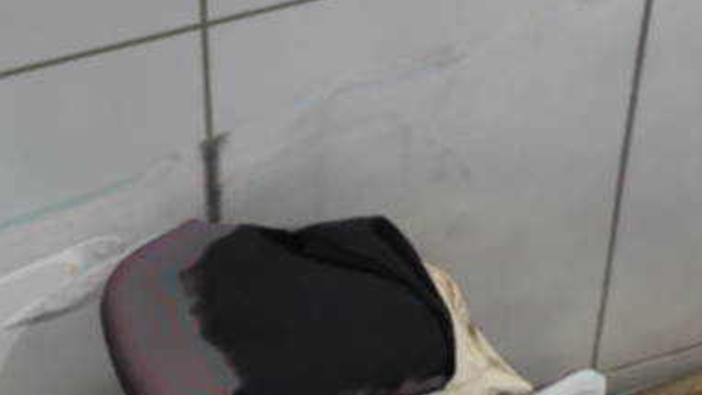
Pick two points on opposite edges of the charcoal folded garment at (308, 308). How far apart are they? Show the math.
Real span ≈ 23.0 cm
Edges: (108, 350), (433, 282)
Span in the image = √((433 - 108)² + (350 - 282)²) = 332 px
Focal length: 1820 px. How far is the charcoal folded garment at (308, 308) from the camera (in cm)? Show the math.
Distance from the camera = focal length · real span / span in the image = 1820 · 23.0 / 332 = 126.1 cm
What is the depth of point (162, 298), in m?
1.22
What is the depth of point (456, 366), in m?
1.23
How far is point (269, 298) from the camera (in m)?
1.21
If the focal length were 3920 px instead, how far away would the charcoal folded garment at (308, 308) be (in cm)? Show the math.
Distance from the camera = focal length · real span / span in the image = 3920 · 23.0 / 332 = 271.6 cm
